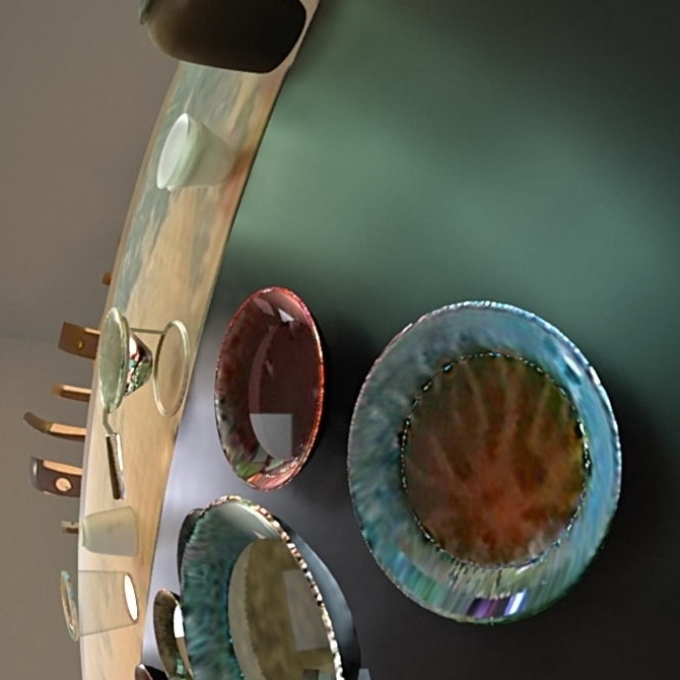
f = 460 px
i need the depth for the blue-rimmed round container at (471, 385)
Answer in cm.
approx. 12.7 cm
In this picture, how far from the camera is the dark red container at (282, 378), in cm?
approx. 19.9 cm
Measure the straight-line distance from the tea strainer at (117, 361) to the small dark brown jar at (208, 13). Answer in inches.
approx. 10.2 in
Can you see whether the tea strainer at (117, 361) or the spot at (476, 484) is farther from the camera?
the tea strainer at (117, 361)
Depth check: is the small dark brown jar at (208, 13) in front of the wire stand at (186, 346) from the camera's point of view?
yes
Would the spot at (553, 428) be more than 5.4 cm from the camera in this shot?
yes
